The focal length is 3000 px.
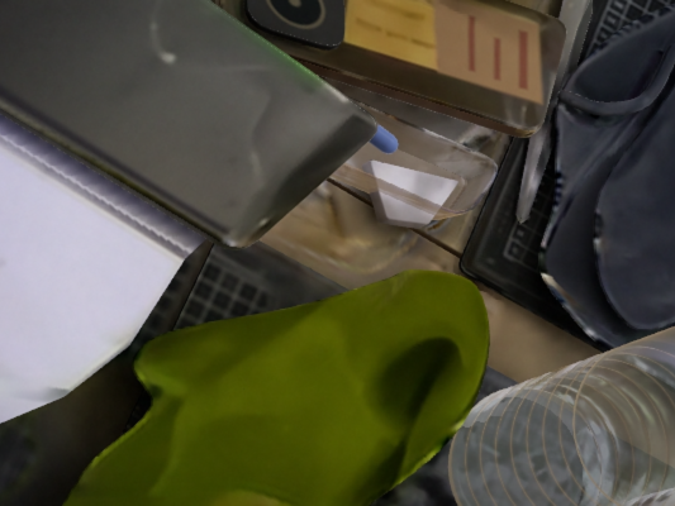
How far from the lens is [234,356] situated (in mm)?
1411

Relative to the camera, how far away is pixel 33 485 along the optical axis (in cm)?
139.6

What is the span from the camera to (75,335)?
1353 mm

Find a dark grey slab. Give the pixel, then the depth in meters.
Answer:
[260, 130], 1.404 meters

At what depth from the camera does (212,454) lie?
139.0 cm

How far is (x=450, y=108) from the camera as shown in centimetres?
147.4

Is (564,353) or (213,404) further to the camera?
(564,353)

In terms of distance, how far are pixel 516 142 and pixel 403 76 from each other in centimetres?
8.6

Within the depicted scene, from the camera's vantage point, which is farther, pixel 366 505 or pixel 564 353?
pixel 564 353

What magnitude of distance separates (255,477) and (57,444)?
0.095 meters

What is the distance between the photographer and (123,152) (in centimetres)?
137.6

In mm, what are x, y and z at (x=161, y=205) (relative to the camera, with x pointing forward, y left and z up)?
(1379, 81, 22)

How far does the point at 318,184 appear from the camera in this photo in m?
1.411

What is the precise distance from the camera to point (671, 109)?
1.531m

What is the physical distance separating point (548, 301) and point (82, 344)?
27.4cm

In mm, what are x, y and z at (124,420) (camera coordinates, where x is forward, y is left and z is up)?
(1419, 101, -79)

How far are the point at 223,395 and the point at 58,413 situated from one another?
0.256 ft
